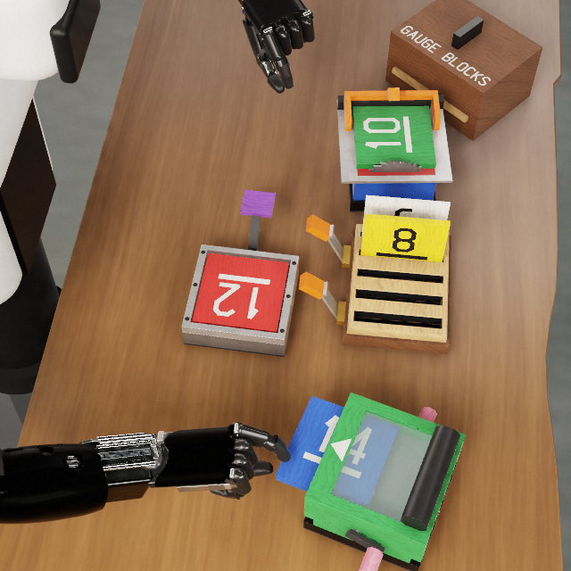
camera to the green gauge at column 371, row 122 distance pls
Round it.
About 1.5 m
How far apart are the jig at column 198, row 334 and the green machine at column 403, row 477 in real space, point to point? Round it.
About 0.3 m
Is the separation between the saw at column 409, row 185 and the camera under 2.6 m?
Yep
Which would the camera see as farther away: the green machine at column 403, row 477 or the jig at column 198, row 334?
The jig
